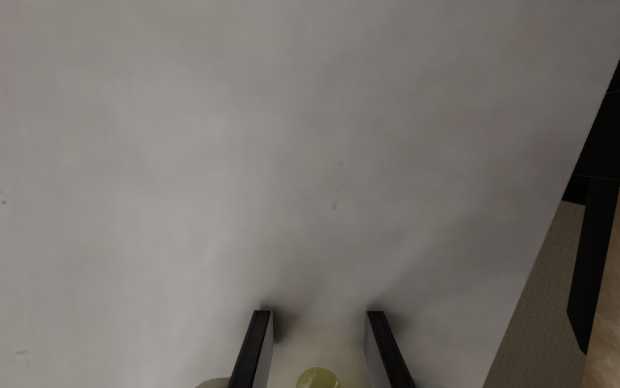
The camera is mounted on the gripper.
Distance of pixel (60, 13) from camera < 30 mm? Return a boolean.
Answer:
false
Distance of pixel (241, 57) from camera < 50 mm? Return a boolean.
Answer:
false
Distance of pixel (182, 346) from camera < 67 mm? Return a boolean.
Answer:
false
